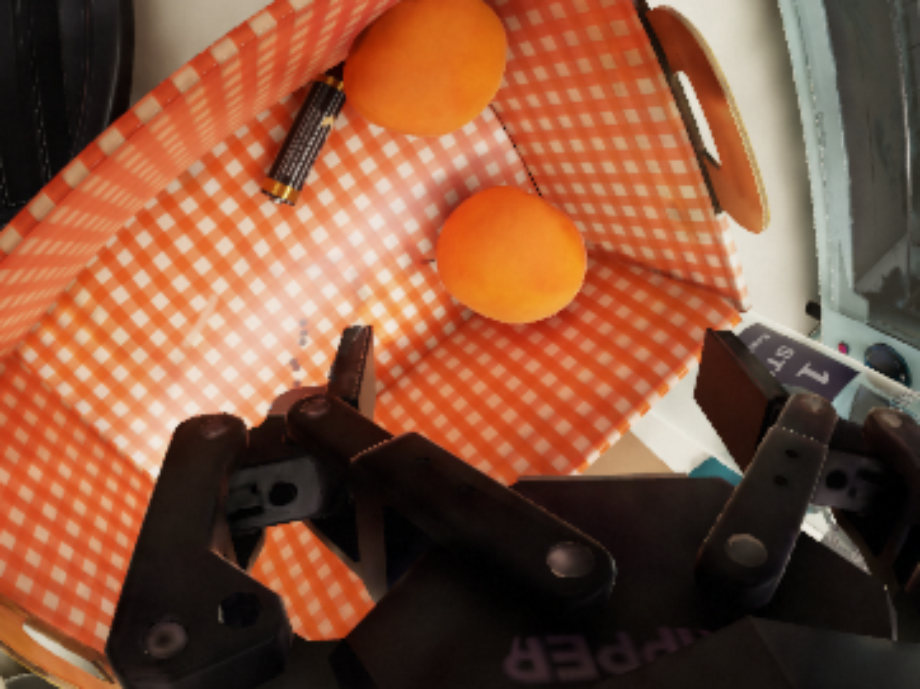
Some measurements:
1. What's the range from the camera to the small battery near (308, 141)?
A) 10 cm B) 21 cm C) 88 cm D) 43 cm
B)
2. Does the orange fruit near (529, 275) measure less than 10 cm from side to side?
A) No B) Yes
B)
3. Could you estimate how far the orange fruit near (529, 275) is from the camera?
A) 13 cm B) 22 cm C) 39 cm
B)
